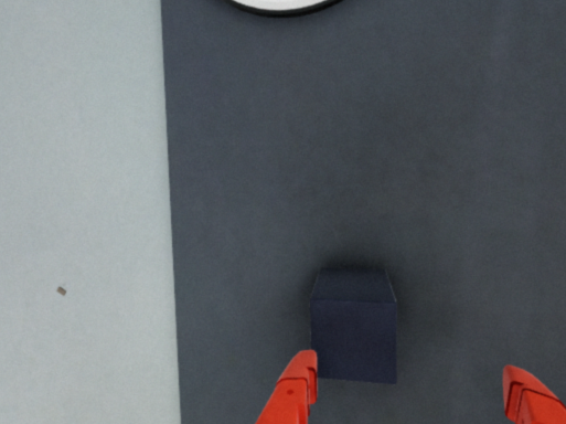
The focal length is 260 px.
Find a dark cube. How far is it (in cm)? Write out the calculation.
Location: (342, 339)
Edge pixels: (310, 326), (397, 326)
Span in pixels = 397 − 310 = 87 px
True span ≈ 2.9 cm
Depth = focal length × true span ÷ span in pixels = 260 × 2.9 ÷ 87 = 8.7 cm
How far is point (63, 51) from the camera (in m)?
0.133
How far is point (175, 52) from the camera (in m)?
0.122
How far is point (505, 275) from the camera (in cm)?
10.9
